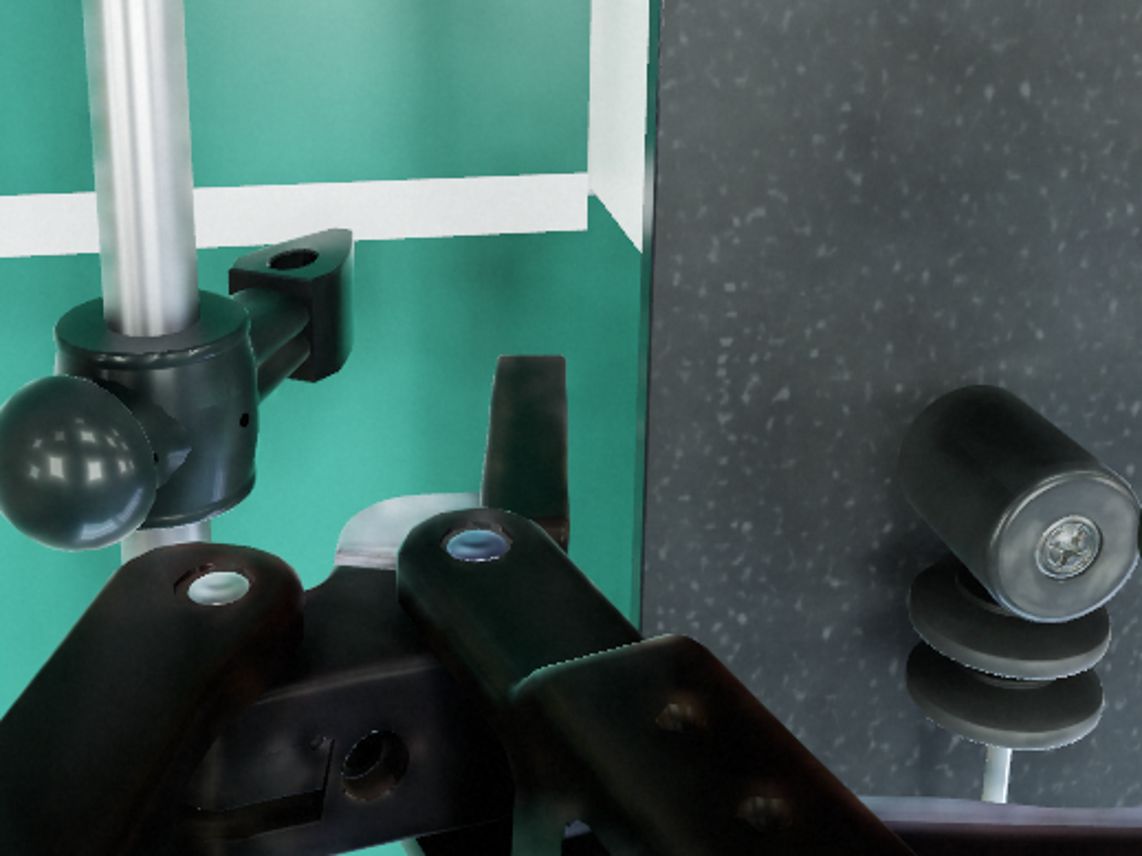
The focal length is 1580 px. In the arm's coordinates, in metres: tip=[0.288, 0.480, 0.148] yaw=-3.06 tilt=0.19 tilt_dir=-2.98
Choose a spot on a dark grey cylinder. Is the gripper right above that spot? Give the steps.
Dark grey cylinder: pixel (1055, 566)
Going straight down, the gripper lands at: (664, 215)
Gap right in the image ≈ 0.054 m
Gap up in the image ≈ -0.047 m
Image right, in the arm's axes = (cos(yaw), sin(yaw)) = (cos(-3.06), sin(-3.06)) = (-0.997, -0.082)
Image up, in the arm's axes = (-sin(yaw), cos(yaw)) = (0.082, -0.997)
Move = gap right · image right + gap up · image up = 0.054 · (-0.997, -0.082) + (-0.047) · (0.082, -0.997) = (-0.058, 0.042) m
Goal = tip + move = (0.288, 0.480) + (-0.058, 0.042) = (0.230, 0.522) m
Distance to move = √((-0.058)² + 0.042²) = 0.072 m
Lined up (within 0.02 m)? 0.072 ≥ 0.02, so no
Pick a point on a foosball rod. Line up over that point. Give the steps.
Foosball rod: pixel (157, 359)
Going straight down, the gripper lands at: (664, 215)
Gap right in the image ≈ -0.078 m
Gap up in the image ≈ -0.030 m
Image right, in the arm's axes = (cos(yaw), sin(yaw)) = (cos(-3.06), sin(-3.06)) = (-0.997, -0.082)
Image up, in the arm's axes = (-sin(yaw), cos(yaw)) = (0.082, -0.997)
Move = gap right · image right + gap up · image up = -0.078 · (-0.997, -0.082) + (-0.030) · (0.082, -0.997) = (0.075, 0.036) m
Goal = tip + move = (0.288, 0.480) + (0.075, 0.036) = (0.363, 0.516) m
Distance to move = √(0.075² + 0.036²) = 0.083 m
Lined up to begin with (within 0.02 m)? 0.083 ≥ 0.02, so no
